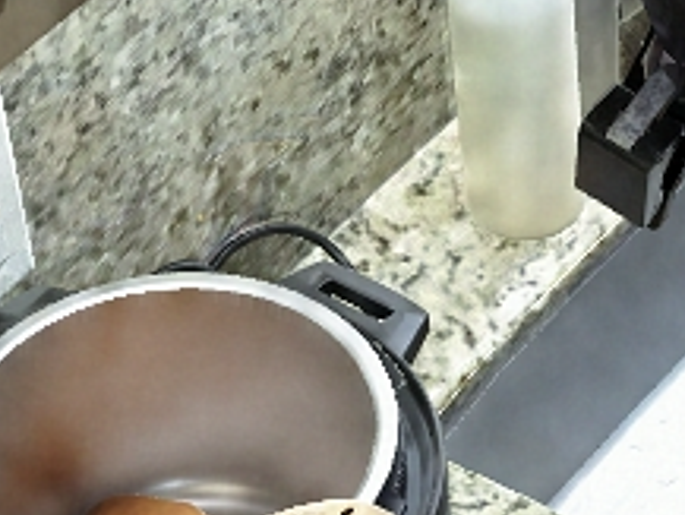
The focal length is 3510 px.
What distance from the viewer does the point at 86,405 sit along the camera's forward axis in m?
1.59

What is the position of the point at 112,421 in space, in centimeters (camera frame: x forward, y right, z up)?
(160.2, -10.5, -7.5)

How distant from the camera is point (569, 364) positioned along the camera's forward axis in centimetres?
189.1

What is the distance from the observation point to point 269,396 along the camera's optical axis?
1.59 metres

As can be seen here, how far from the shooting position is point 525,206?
184.3cm

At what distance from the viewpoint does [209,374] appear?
5.217ft

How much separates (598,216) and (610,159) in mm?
756

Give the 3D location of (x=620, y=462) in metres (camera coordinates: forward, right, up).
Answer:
(1.954, 0.155, -0.114)

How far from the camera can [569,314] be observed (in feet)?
6.13

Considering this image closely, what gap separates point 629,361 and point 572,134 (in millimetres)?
175

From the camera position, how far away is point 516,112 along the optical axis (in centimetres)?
179.8

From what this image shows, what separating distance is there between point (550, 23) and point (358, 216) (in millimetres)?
185

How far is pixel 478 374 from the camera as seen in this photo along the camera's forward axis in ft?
5.90

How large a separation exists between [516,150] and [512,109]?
28mm

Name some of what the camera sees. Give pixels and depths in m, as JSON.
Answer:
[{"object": "white soap bottle", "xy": [509, 181], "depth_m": 1.832}]
